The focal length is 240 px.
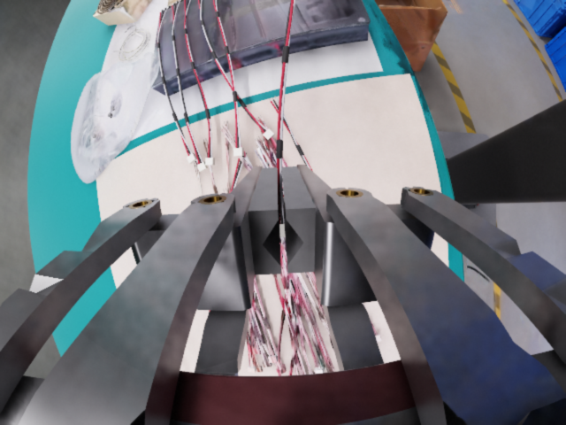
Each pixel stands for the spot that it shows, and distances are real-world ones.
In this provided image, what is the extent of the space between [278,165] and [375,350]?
9.2 cm

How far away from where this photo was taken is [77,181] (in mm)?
269

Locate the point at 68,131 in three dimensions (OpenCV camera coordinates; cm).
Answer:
(-35.8, -13.5, 28.1)

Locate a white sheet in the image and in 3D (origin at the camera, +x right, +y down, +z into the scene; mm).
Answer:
[332, 55], at (43, -135, 178)

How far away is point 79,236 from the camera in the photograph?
0.270 m

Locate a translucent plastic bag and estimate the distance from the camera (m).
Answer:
(123, 94), 0.217 m

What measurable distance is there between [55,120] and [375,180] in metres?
0.544

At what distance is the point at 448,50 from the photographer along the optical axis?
2.553ft

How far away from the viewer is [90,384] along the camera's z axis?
10 mm

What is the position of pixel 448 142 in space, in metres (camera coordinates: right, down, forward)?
(0.654, -0.274, 0.786)

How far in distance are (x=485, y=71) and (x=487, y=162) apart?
0.769m

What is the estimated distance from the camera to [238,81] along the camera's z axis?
20.0cm

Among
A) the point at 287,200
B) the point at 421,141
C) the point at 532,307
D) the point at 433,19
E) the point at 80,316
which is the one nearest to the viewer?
the point at 532,307

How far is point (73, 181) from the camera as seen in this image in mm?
272

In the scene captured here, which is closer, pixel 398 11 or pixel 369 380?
pixel 369 380

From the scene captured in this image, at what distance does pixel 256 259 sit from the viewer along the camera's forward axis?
0.066 metres

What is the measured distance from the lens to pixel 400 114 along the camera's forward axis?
0.541 ft

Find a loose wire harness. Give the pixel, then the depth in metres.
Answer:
(295, 342), 0.175 metres

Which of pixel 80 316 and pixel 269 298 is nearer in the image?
pixel 269 298

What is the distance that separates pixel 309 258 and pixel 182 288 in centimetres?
4.7
